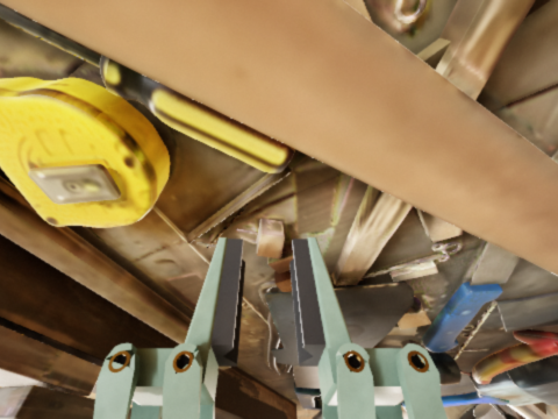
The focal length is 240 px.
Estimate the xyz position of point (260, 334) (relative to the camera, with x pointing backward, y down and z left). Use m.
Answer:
(-0.242, 0.124, 0.020)

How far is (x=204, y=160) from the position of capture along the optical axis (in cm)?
11.5

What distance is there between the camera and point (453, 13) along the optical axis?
82mm

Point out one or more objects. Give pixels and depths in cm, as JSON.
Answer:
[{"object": "yellow tape measure", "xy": [114, 174], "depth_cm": 9.1}, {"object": "small wooden block", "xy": [272, 240], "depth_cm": 13.4}, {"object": "blue handled knife", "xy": [450, 322], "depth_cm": 21.1}]

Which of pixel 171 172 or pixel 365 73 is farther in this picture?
pixel 171 172

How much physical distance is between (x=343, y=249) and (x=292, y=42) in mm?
121

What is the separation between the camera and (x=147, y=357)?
7.7 centimetres

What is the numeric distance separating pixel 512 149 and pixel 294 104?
87 millimetres

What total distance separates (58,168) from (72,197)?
14mm

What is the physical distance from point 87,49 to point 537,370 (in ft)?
1.499

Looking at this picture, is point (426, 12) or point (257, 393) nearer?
point (426, 12)

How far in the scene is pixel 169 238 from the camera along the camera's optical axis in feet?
0.487

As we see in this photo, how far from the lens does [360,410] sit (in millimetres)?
68

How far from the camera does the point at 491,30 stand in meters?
0.078

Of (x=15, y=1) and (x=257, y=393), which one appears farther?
(x=257, y=393)

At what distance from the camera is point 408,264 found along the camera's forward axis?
0.553 feet

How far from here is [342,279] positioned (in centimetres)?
16.9

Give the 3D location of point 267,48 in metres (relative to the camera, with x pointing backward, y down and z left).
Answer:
(-0.070, -0.046, 0.004)
